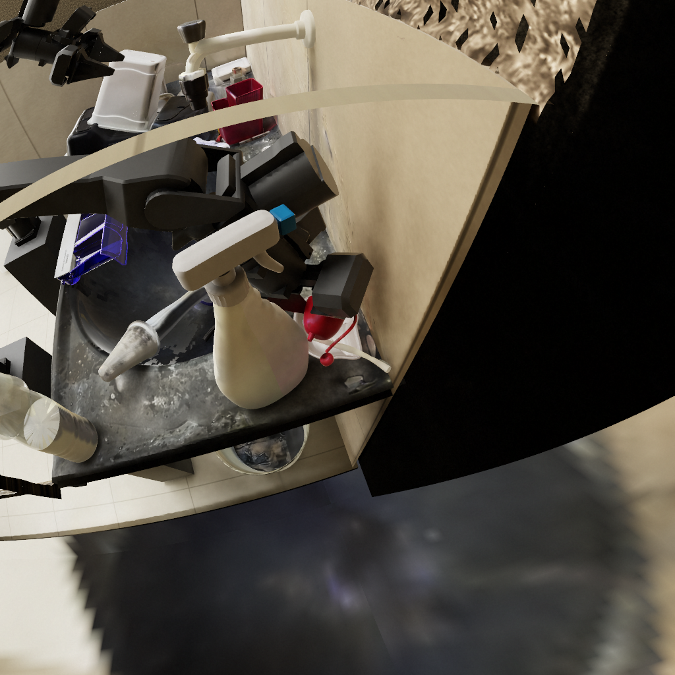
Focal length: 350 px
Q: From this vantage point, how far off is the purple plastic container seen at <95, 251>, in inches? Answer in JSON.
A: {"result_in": 20.7}
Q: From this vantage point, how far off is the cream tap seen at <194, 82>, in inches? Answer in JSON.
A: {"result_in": 11.9}
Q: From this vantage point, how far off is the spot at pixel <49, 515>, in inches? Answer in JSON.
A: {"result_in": 40.0}
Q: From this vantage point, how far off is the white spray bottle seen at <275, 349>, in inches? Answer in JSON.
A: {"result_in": 12.8}
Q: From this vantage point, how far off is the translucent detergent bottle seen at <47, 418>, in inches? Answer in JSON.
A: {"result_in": 11.4}
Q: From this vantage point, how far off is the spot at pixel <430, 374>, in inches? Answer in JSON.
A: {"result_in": 14.5}
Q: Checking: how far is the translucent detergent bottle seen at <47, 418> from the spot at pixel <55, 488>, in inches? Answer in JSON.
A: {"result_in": 5.9}
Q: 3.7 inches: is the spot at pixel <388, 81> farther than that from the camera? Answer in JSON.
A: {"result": true}
